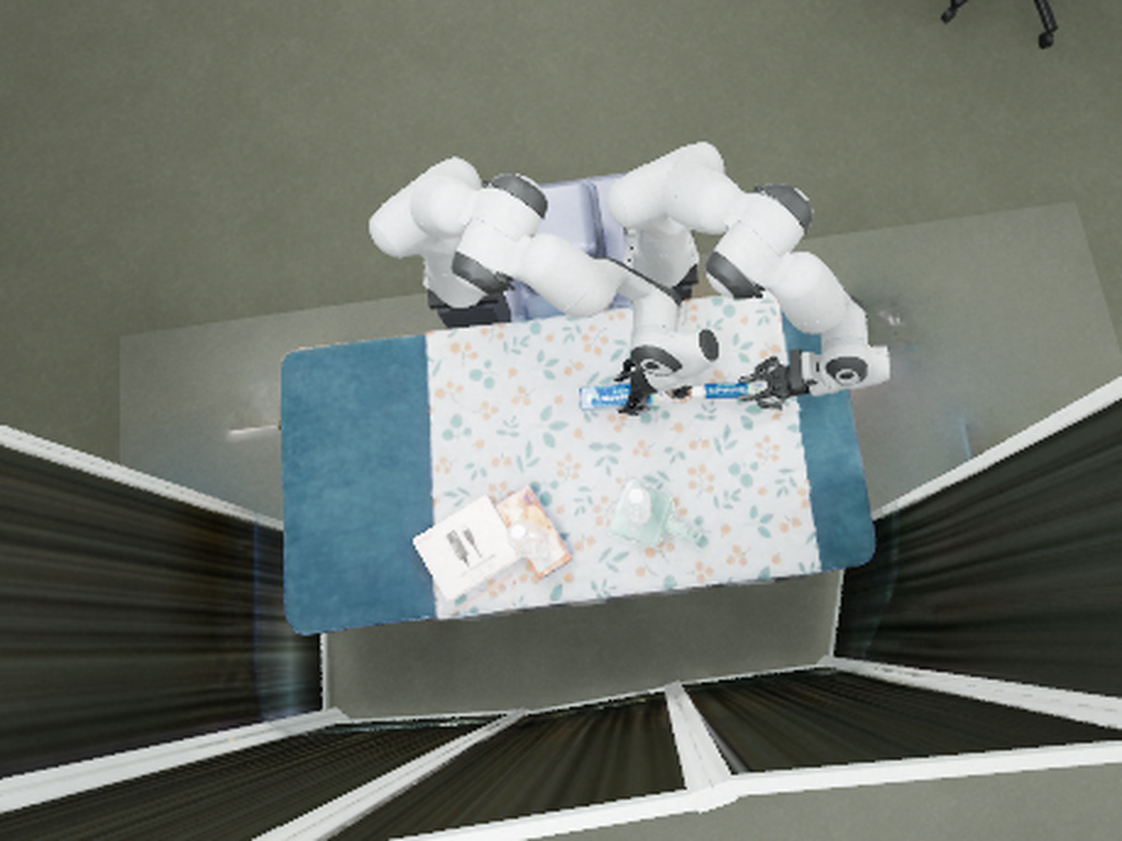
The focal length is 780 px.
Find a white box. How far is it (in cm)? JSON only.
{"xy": [482, 556], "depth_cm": 177.2}
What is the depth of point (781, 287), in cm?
137.7
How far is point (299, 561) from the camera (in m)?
1.815
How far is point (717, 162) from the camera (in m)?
1.583
